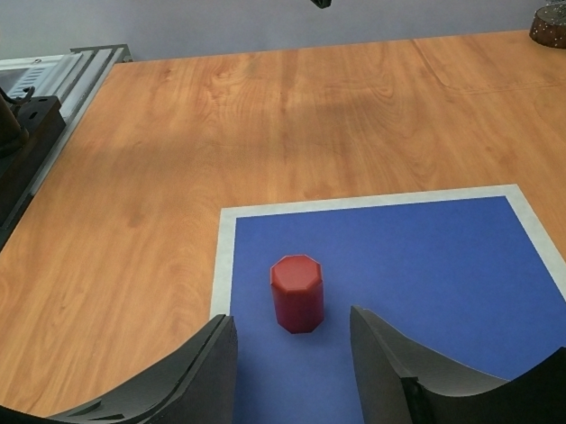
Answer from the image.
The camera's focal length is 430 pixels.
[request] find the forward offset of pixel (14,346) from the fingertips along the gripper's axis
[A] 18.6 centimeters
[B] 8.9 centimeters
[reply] [B]
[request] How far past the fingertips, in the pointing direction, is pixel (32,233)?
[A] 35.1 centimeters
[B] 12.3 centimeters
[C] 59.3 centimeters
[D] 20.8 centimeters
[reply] [D]
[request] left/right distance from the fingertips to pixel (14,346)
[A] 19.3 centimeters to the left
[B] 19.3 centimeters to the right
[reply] [A]
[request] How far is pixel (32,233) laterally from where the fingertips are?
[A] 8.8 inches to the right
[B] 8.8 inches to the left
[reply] [B]
